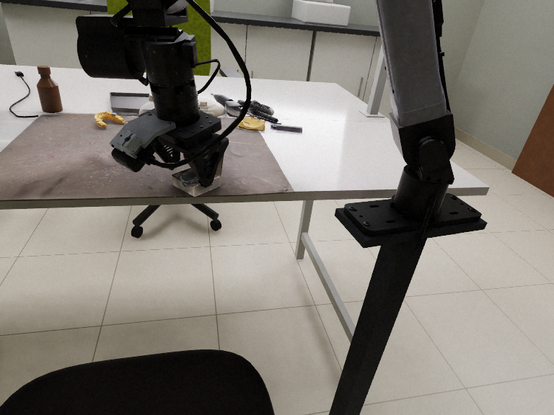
sensor-to-open cardboard box located at (196, 189) distance: 54 centimetres.
the brown bottle located at (51, 100) depth (from camera): 78 centimetres.
the yellow dental model located at (118, 119) depth estimate: 76 centimetres.
pixel (277, 163) range from camera: 68 centimetres.
lens-to-pixel (303, 106) distance: 104 centimetres.
pixel (468, 361) depth: 128 centimetres.
3D distance between the yellow dental model located at (118, 119) and the open cardboard box located at (196, 189): 35 centimetres.
